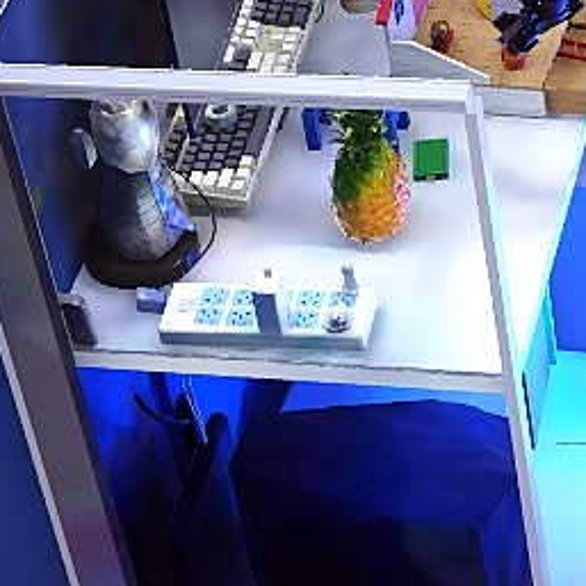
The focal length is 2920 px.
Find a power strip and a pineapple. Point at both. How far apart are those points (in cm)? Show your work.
Power strip: pixel (256, 324), depth ≈ 358.6 cm
Pineapple: pixel (359, 210), depth ≈ 367.6 cm
Offset in the image plane ≈ 18.8 cm
Depth offset = 367.6 − 358.6 = 9.0 cm
Distance = √(offset in the image plane² + depth offset²) = √(18.8² + 9.0²) = 20.8 cm
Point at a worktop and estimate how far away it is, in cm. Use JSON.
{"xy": [429, 151], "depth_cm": 382.7}
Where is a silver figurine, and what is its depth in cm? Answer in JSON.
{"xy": [149, 251], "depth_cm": 368.8}
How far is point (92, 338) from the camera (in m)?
3.63
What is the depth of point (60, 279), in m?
3.69
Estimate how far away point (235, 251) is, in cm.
374.2
